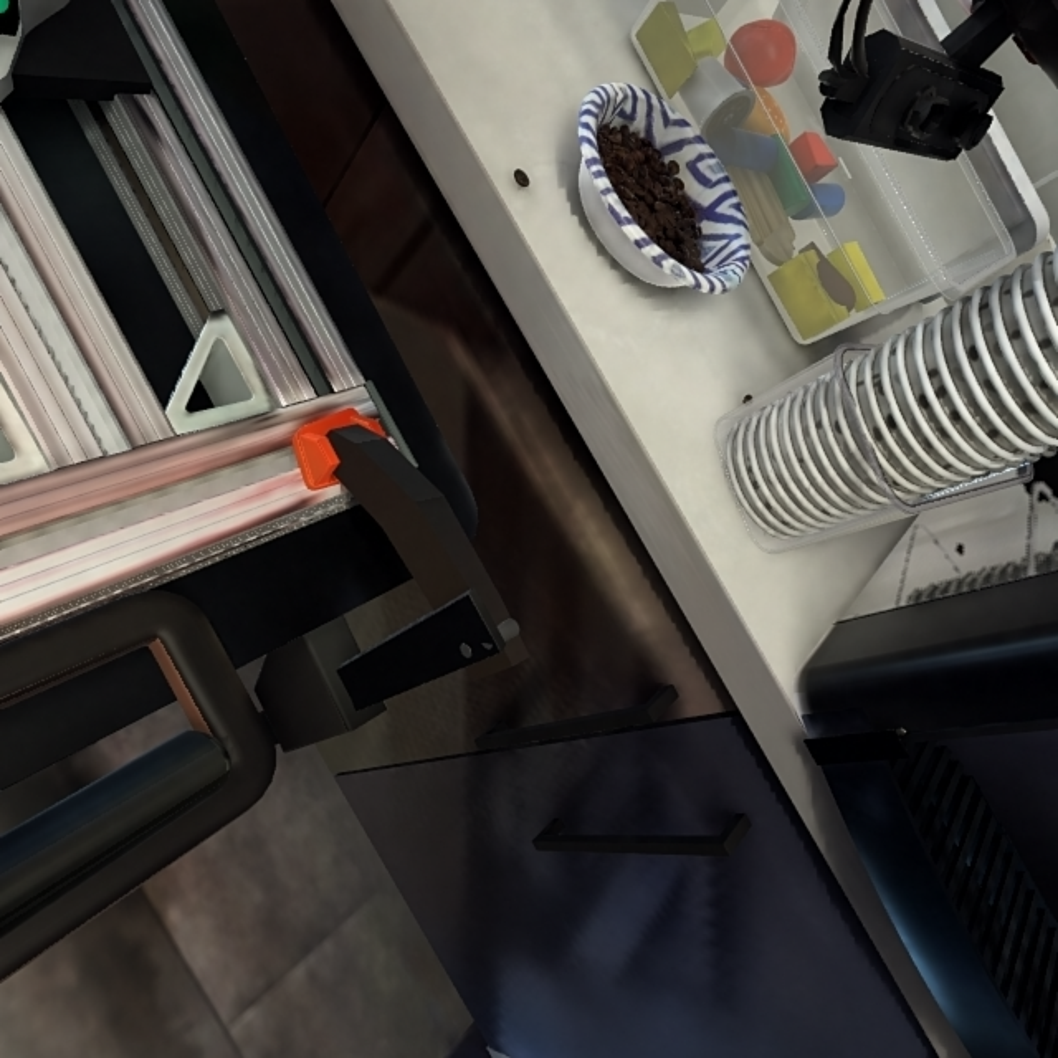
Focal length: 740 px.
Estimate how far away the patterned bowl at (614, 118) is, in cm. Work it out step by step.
True size ≈ 14.3 cm
Edges: (601, 84), (705, 292)
Size in the image = √((705 - 601)² + (292 - 84)²) = 233 px
Distance = focal length · true size / size in the image = 740 · 14.3 / 233 = 45.4 cm
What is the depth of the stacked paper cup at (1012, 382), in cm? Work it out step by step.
True size ≈ 7.8 cm
Edges: (972, 294), (1039, 441)
Size in the image = √((1039 - 972)² + (441 - 294)²) = 162 px
Distance = focal length · true size / size in the image = 740 · 7.8 / 162 = 35.6 cm
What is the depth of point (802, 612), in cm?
47.2
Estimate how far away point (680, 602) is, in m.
0.461
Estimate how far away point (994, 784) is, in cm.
44.4
